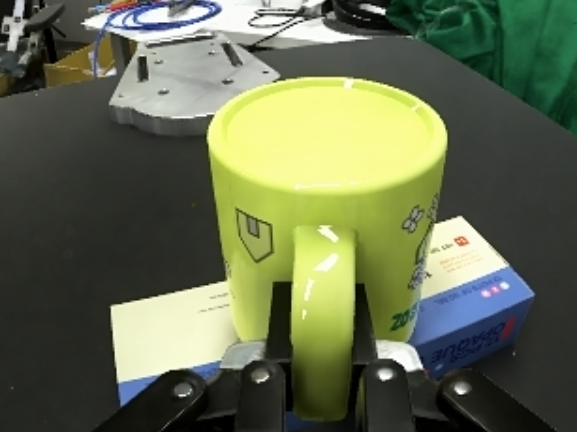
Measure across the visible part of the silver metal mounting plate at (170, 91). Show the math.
Actual size ≈ 18.4 cm
Edges: (112, 95), (278, 72)
Apparent size = √((278 - 112)² + (95 - 72)²) = 168 px
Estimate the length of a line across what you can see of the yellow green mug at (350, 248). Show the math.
Actual size ≈ 7.5 cm
Edges: (221, 248), (430, 248)
Apparent size = 430 - 221 = 209 px
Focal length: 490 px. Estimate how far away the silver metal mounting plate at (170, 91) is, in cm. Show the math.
Depth = focal length · actual size / apparent size = 490 · 18.4 / 168 = 53.7 cm
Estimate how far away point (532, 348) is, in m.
0.240
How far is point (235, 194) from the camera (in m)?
0.149
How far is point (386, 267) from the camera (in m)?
0.154
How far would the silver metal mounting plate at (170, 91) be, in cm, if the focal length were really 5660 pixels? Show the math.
Depth = focal length · actual size / apparent size = 5660 · 18.4 / 168 = 619.9 cm
